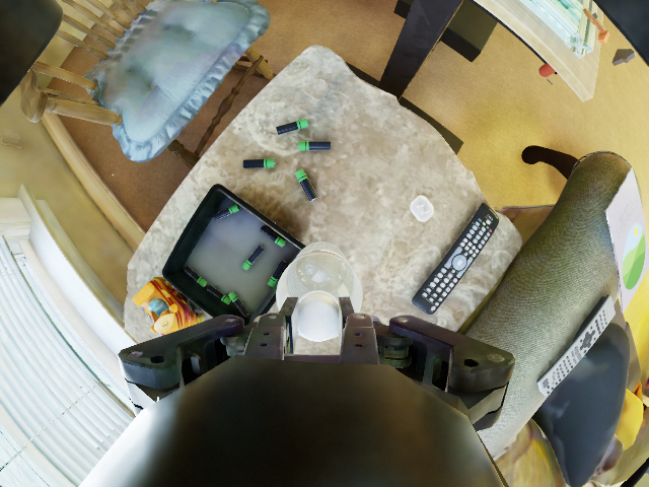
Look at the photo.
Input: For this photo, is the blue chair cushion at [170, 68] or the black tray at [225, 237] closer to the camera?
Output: black tray
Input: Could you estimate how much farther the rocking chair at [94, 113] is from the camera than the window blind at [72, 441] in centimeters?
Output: 18.2
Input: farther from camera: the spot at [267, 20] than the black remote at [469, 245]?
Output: yes
